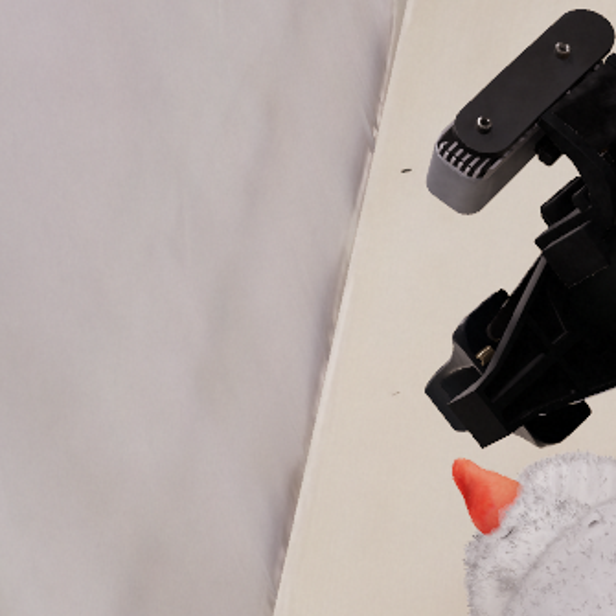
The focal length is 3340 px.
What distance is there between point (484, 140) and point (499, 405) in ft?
0.298

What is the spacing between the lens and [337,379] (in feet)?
5.646

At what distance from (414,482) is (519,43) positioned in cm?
36.1

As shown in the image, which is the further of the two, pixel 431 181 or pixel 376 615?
pixel 376 615

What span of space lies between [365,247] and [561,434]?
0.632 metres

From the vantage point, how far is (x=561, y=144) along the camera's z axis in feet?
3.708

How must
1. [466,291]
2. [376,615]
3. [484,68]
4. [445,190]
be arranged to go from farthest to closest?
1. [484,68]
2. [466,291]
3. [376,615]
4. [445,190]

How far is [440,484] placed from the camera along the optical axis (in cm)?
163.3

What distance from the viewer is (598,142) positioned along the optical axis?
113.3cm

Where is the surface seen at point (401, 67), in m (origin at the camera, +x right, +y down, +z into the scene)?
(0.054, -0.138, 1.923)

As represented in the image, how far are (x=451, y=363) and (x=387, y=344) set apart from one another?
0.530m

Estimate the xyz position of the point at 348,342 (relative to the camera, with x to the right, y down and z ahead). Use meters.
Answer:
(0.021, 0.018, 1.742)

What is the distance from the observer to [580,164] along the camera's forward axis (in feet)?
3.707

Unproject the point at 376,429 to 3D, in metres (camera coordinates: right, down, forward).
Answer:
(0.034, 0.061, 1.681)

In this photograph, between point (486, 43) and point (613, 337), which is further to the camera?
point (486, 43)

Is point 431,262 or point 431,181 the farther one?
point 431,262

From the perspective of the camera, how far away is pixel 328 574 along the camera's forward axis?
160.8 centimetres

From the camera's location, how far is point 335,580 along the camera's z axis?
1.603 m

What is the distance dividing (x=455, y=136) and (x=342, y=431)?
0.577 m

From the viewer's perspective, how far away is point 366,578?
5.241ft

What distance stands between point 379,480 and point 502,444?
0.208 feet

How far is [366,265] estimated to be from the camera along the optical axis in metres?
1.788

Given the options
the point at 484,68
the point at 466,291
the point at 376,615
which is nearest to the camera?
the point at 376,615
